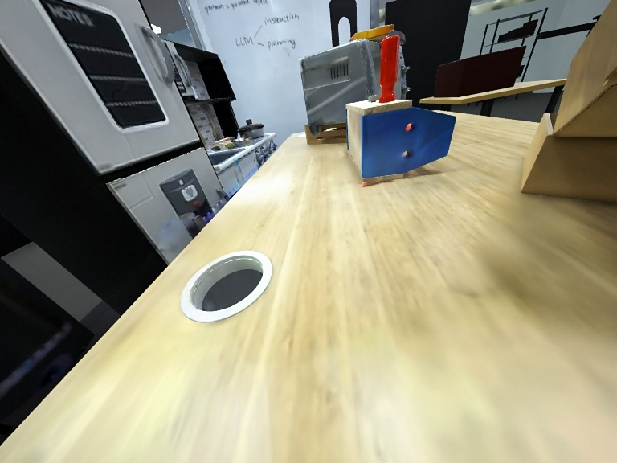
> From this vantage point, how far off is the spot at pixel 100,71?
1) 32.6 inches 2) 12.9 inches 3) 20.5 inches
2)
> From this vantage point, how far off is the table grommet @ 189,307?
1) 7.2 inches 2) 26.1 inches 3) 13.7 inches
1)
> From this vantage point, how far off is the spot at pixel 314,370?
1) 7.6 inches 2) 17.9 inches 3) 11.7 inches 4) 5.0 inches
4)
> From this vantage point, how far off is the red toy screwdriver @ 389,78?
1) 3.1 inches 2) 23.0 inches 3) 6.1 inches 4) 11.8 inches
4)
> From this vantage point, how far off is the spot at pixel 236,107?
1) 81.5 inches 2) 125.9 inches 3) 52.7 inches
3)
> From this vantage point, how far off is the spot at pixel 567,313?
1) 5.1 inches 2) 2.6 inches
1)
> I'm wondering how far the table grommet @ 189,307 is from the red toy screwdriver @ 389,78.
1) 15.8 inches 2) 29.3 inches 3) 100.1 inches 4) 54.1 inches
1)
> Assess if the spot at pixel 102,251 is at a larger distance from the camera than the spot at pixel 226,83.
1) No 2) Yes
1)
